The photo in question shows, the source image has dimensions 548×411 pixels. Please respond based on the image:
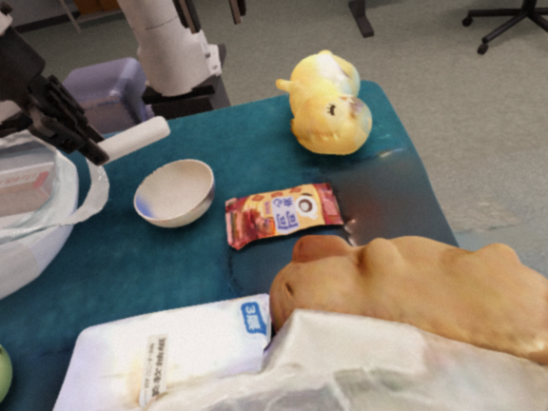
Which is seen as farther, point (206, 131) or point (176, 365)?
point (206, 131)

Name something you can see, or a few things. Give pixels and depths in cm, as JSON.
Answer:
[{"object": "brown capybara plush", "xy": [519, 296], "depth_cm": 27.6}, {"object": "biscuit snack packet", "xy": [316, 199], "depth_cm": 49.3}, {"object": "yellow animal plush", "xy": [316, 111], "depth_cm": 51.6}]

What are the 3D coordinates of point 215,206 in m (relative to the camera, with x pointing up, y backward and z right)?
(-0.002, -0.547, -0.091)

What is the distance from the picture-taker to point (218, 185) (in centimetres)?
57.9

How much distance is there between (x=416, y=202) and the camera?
1.550ft

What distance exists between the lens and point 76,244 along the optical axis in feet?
1.825

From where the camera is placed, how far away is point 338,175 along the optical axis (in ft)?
1.759

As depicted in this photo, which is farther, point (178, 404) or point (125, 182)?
point (125, 182)

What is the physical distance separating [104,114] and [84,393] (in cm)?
70.9

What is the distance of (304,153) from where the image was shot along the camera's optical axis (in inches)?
23.07

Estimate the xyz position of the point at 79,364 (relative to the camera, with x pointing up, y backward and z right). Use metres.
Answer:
(-0.158, -0.352, -0.193)

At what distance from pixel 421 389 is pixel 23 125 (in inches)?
39.92

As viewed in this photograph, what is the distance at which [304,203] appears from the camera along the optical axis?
488mm

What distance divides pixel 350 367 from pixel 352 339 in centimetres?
2.2

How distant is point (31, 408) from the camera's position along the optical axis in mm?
398

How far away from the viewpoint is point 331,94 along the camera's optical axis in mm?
531

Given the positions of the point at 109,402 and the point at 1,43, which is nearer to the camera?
the point at 109,402

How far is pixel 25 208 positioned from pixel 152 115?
42.7cm
